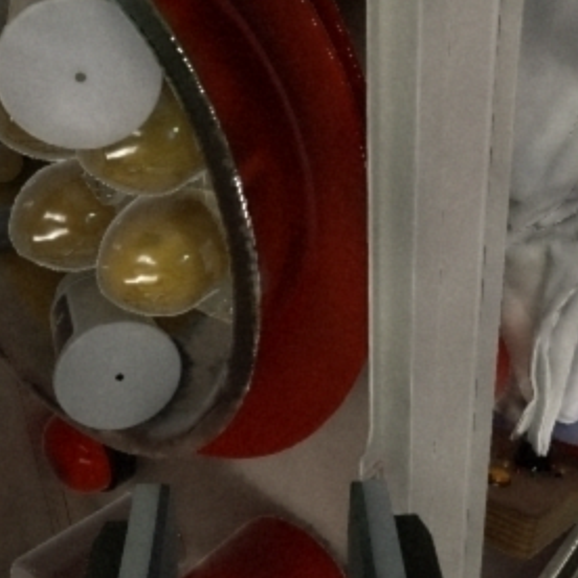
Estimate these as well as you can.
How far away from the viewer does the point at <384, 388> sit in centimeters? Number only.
25
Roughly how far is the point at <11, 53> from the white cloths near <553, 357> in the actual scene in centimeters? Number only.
39
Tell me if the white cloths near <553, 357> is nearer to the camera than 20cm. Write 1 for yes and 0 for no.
0
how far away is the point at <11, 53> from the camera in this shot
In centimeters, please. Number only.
20
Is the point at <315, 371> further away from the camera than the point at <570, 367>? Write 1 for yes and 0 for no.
0
